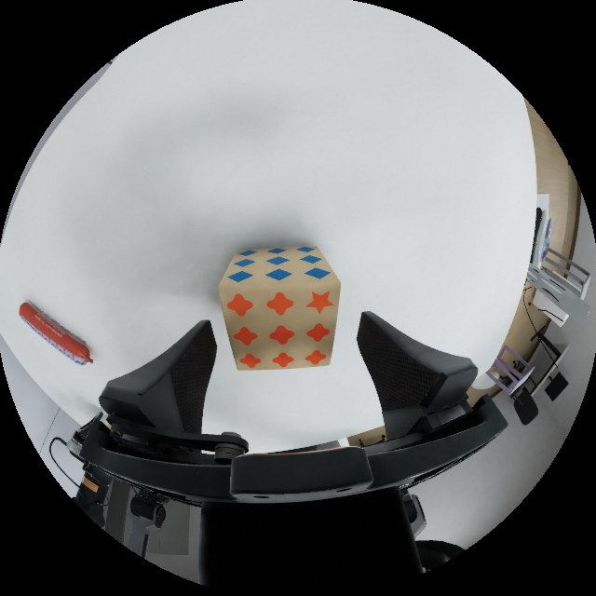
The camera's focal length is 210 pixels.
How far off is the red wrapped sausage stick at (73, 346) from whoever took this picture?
14.1 cm
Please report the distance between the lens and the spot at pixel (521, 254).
16.0 cm
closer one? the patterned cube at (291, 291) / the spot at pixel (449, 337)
the patterned cube at (291, 291)
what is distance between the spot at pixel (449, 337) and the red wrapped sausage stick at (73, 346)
46.8 cm
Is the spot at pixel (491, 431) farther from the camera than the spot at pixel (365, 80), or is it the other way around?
the spot at pixel (365, 80)
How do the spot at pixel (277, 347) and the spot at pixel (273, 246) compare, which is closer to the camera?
the spot at pixel (277, 347)
